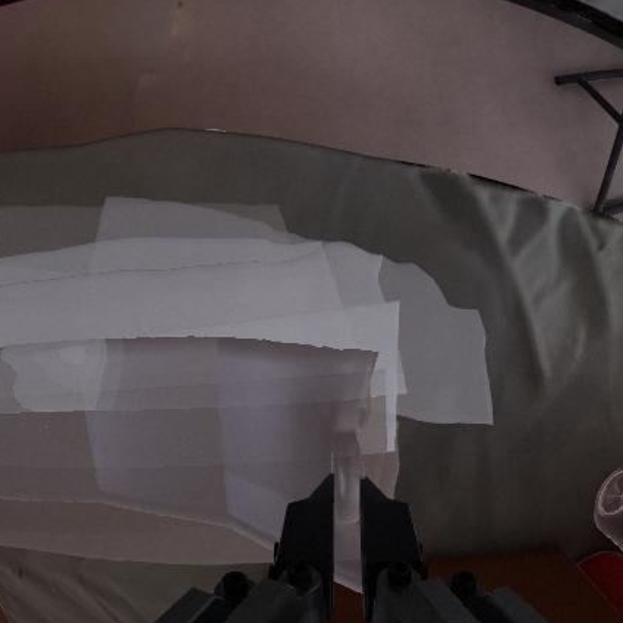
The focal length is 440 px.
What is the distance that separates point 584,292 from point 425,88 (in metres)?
0.602

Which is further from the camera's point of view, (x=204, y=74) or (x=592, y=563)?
(x=204, y=74)

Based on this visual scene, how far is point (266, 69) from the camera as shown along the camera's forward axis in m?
0.704

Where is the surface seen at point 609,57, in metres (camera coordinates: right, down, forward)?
(0.633, -0.586, 0.713)

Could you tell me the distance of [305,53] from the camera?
0.703m

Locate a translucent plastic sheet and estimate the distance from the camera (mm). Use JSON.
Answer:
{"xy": [271, 446], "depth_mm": 185}

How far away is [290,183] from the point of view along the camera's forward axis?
0.808ft

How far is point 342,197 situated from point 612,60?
3.064ft

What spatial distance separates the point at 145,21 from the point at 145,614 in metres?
0.904

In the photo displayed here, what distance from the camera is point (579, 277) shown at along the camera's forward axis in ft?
0.847

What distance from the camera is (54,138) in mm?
700

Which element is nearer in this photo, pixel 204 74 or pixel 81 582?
pixel 81 582

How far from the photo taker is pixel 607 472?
0.892 feet

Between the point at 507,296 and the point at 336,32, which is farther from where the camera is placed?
the point at 336,32

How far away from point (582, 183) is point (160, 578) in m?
0.924

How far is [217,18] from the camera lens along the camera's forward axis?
688 mm

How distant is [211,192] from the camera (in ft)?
0.802

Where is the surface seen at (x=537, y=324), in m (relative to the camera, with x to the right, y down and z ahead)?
(0.145, 0.006, 0.259)
